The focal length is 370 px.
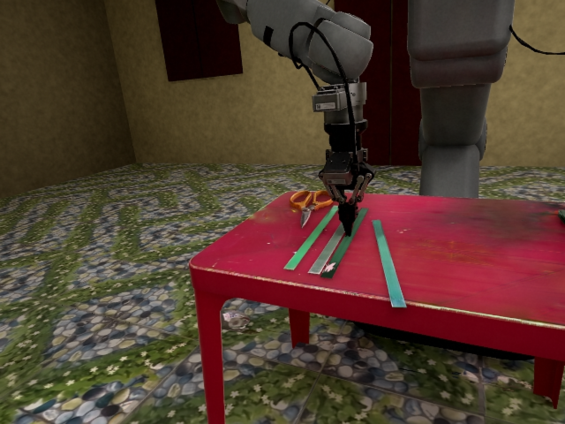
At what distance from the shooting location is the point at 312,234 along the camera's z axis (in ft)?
2.251

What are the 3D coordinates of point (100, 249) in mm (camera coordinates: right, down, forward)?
(-1007, 207, 2067)

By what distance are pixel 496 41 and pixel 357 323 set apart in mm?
811

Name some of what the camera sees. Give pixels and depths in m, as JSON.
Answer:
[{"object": "light green strip", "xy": [328, 215], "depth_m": 0.769}, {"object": "teal green strip", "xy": [390, 273], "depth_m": 0.531}, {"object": "orange handled scissors", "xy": [304, 218], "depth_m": 0.755}]

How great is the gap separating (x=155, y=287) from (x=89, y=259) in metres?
0.589

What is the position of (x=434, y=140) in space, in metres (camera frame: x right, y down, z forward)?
(0.475, -0.222, 1.167)

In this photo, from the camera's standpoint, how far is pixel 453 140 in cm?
114.2

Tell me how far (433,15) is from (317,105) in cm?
46.6

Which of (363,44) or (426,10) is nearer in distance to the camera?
(363,44)

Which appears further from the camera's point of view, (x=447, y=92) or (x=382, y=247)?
(x=447, y=92)

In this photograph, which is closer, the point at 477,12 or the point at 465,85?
the point at 477,12

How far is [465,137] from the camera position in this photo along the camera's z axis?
3.662 ft

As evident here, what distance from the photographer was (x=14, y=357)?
3.990 feet

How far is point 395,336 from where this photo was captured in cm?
107.2

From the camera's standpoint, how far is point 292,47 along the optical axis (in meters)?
0.613

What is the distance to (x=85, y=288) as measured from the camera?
1.638m

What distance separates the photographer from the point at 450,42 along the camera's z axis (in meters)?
0.801

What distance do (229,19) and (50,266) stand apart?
1677mm
